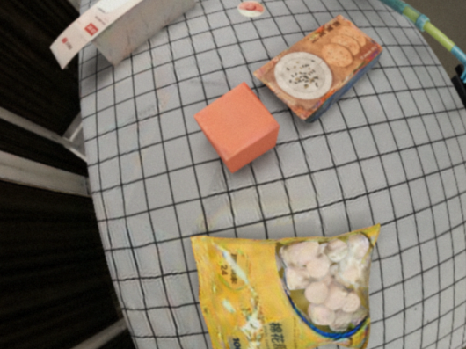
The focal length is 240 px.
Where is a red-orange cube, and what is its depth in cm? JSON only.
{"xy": [231, 115], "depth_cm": 26.3}
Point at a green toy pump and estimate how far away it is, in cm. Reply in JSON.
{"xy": [423, 23], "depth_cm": 21.3}
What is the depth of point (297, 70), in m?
0.289
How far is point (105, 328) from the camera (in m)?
0.682
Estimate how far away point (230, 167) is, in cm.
28.9
